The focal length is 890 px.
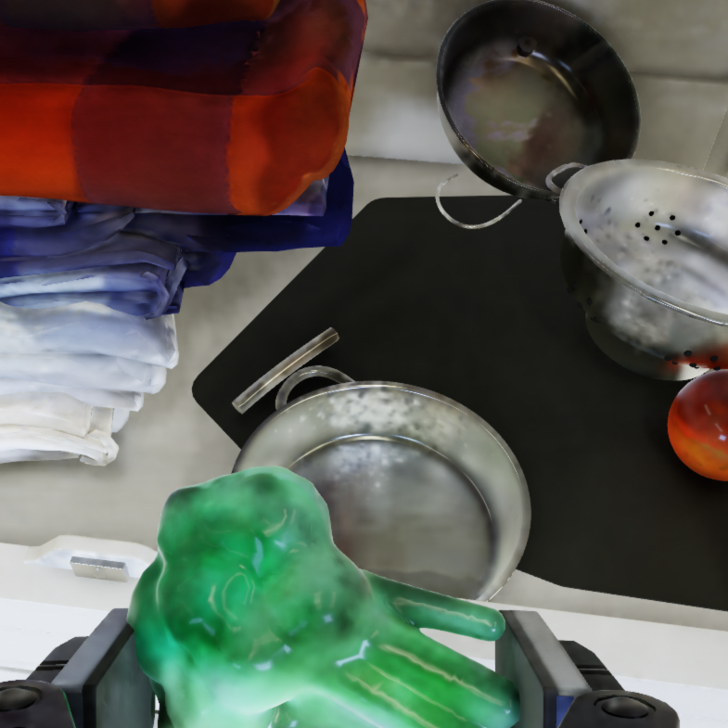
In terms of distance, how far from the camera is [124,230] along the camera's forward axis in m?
0.259

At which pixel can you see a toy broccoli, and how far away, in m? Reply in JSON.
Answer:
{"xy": [321, 658], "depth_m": 0.126}

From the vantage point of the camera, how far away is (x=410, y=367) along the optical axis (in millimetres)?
350

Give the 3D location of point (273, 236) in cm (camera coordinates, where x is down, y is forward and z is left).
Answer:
(-3.9, 27.4, 2.8)

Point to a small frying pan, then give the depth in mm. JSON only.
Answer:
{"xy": [524, 91], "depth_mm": 385}

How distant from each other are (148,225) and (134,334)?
3.3 centimetres

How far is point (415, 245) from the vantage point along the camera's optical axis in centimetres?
40.1

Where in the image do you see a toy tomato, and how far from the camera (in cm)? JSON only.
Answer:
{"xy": [709, 427], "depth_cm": 29.5}

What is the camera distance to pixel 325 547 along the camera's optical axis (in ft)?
0.425

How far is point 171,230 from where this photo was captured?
0.847 ft

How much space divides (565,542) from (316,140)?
15.9 centimetres

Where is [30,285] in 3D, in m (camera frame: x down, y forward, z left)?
(-0.024, 0.261, 0.100)

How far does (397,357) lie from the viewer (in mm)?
353

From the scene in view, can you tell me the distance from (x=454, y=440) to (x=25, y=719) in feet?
0.739

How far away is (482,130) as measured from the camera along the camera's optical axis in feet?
1.221

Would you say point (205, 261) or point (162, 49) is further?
point (205, 261)

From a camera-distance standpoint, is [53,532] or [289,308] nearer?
[53,532]

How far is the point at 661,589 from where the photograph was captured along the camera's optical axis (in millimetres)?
288

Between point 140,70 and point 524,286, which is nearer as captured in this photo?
point 140,70

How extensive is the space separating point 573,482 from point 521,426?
2.9cm
